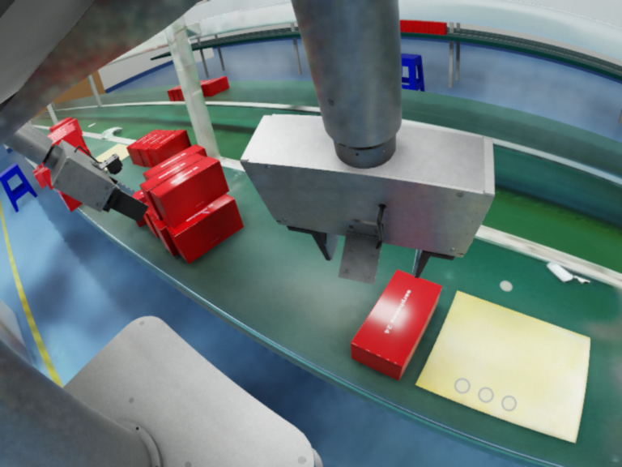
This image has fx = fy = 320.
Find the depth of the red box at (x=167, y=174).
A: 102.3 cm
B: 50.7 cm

B

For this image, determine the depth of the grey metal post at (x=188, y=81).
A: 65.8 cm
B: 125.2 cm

A

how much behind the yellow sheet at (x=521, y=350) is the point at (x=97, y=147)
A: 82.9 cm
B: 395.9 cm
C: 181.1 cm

A

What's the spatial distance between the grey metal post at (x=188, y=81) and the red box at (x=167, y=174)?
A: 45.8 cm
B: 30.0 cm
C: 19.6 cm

B

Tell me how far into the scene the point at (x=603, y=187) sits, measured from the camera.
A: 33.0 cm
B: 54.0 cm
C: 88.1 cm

B

